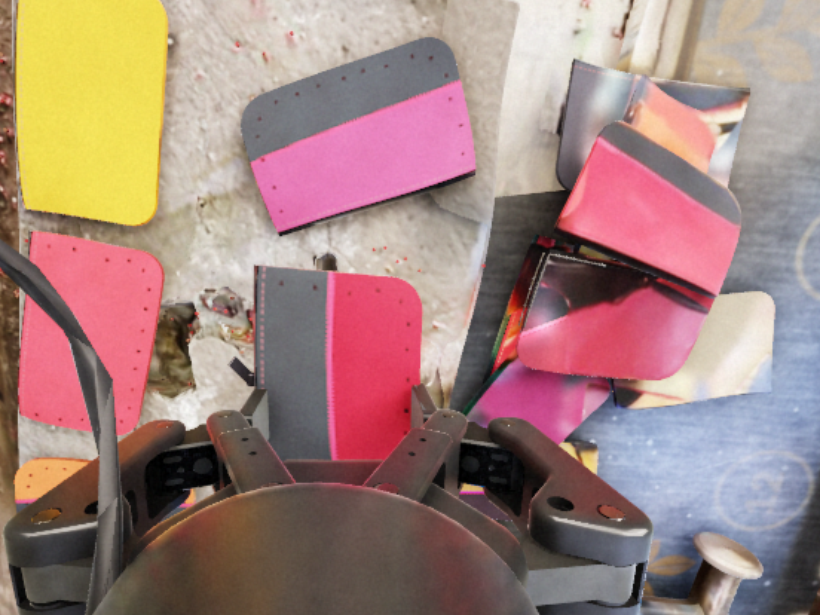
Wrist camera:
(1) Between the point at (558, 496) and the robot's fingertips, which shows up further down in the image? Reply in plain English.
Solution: In the image, the point at (558, 496) appears further down.
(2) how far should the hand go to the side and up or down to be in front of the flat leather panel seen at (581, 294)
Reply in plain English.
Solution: Adjust 5.5 inches to the right and 1.6 inches up.
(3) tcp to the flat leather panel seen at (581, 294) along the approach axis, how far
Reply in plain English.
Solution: 2.4 inches in the pointing direction.
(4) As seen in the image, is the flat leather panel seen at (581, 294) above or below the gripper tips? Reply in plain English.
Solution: In the image, the flat leather panel seen at (581, 294) is above the gripper tips.
